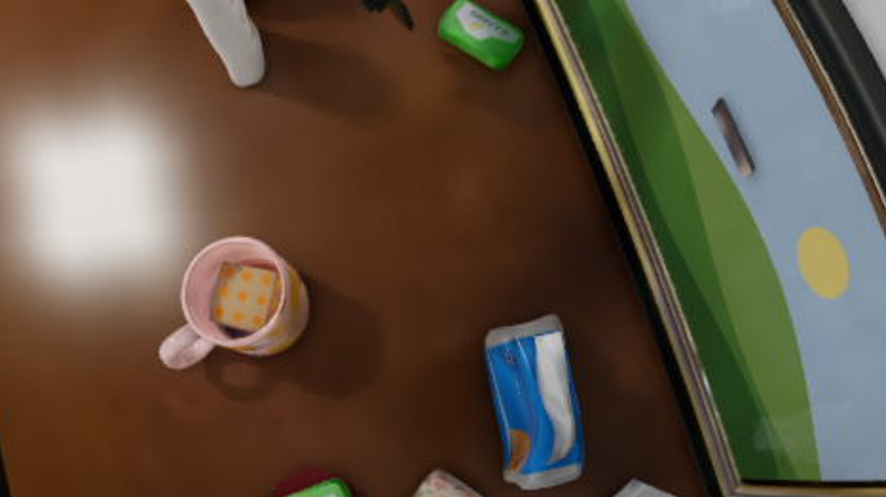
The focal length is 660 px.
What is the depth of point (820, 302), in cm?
40.5
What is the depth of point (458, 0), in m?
0.707
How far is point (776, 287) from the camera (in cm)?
44.8
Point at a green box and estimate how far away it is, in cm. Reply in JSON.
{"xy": [471, 33], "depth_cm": 69.4}
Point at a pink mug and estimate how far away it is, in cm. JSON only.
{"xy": [295, 304], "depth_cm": 54.9}
